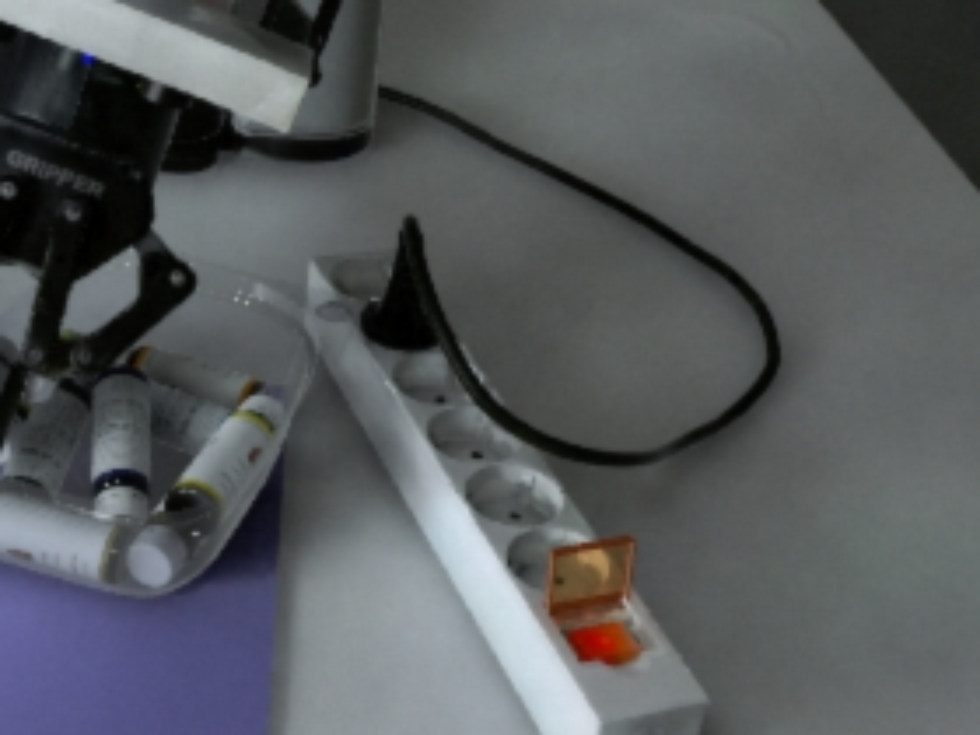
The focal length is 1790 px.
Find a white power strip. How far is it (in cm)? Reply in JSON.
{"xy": [589, 698], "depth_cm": 63.0}
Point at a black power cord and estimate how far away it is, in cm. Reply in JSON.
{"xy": [761, 313], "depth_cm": 90.8}
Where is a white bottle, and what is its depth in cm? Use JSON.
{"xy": [110, 421], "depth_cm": 73.8}
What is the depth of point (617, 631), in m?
0.662
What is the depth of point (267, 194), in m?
0.982
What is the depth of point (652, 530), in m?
0.775
